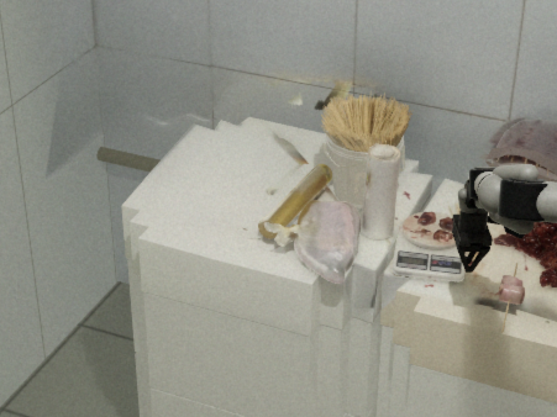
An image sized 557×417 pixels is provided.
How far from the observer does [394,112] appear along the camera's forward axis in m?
2.773

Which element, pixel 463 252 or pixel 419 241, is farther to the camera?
pixel 419 241

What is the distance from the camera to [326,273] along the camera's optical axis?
8.263ft

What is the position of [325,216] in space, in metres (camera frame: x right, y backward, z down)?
(0.110, -2.652, 0.019)

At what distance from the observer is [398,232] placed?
266.7cm

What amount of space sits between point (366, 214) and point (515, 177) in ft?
2.561

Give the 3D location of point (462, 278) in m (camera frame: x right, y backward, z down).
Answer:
(0.412, -2.533, 0.156)

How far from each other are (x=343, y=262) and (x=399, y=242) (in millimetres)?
168

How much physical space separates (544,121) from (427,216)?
44.6cm

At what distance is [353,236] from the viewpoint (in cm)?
260.9

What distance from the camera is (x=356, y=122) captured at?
9.170 ft

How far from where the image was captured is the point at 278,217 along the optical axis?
8.747ft

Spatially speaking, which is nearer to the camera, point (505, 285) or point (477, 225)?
point (477, 225)

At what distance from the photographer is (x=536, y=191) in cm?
186.3

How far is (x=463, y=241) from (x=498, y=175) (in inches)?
13.59

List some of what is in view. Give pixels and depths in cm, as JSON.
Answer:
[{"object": "bagged meat skewers", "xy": [539, 147], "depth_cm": 273.1}, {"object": "white kitchen scale", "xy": [409, 244], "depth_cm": 261.8}]

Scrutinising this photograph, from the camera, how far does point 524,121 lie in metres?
2.878
